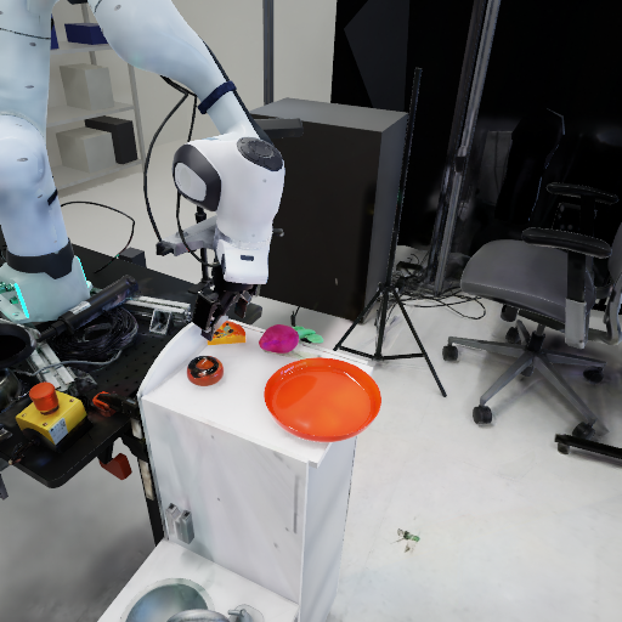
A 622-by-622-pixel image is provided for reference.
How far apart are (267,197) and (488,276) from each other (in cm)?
136.2

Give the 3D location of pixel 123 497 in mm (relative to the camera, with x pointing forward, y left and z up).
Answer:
(1599, 588, -584)

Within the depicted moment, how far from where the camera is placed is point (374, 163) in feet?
6.76

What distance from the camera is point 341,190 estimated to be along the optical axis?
217.4 cm

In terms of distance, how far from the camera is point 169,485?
894mm

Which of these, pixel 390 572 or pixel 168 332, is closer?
pixel 168 332

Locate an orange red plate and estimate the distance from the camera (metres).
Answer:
(334, 384), 0.841 metres

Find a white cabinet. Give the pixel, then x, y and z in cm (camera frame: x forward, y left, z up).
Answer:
(184, 341), at (87.1, 21.6, -5.3)

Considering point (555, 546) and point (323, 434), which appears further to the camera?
point (555, 546)

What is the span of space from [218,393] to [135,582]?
16.41 inches

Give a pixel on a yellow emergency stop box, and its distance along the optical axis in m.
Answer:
(61, 411), 0.840 m

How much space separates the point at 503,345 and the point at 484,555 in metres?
0.89

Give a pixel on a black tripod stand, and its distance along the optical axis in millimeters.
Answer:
[378, 356], 2157 millimeters

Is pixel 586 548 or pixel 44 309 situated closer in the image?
pixel 44 309

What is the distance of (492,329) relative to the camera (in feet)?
8.11

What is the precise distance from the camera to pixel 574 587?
1413mm

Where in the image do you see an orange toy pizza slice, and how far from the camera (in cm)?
[237, 332], 92.9 cm

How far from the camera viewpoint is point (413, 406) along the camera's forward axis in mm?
1998

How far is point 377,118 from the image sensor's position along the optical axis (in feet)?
7.18

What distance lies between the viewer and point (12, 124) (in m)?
0.85

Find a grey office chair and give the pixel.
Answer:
(560,305)

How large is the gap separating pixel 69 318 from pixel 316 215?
1.42 metres

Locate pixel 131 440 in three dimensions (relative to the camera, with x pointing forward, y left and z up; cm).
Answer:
(92.4, 32.4, -23.4)
